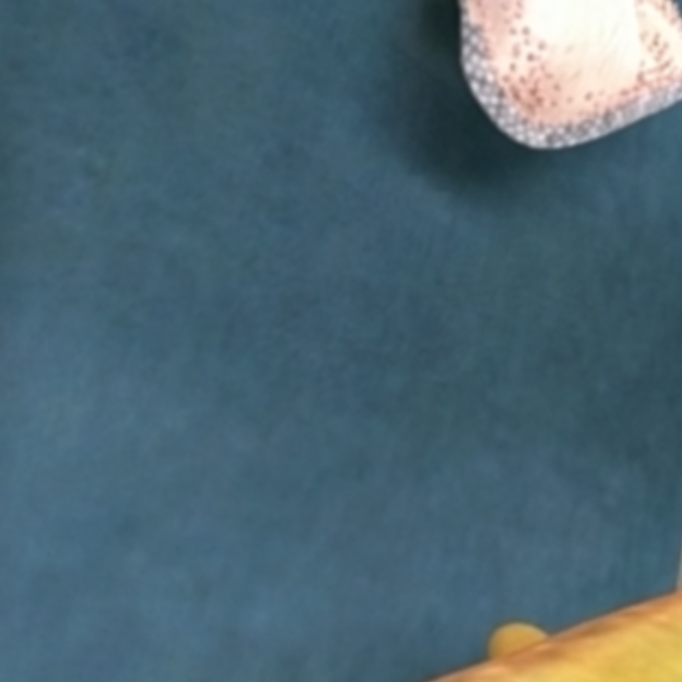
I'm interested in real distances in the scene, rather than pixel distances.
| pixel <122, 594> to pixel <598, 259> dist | 228 millimetres |
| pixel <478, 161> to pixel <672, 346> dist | 129 millimetres |
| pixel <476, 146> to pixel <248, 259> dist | 108 millimetres |
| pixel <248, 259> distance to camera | 243 millimetres |
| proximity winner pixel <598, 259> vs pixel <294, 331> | pixel <294, 331> |
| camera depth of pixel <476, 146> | 305 millimetres |
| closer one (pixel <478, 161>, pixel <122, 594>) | pixel <122, 594> |
